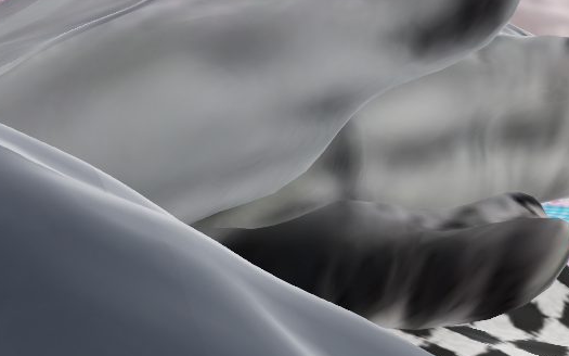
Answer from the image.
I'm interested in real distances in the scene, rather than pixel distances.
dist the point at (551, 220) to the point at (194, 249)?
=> The point at (551, 220) and the point at (194, 249) sit about 0.197 metres from each other.
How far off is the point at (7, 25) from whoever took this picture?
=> From the viewpoint of this photo, the point at (7, 25) is 0.367 metres away.
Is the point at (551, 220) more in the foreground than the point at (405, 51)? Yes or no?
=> No
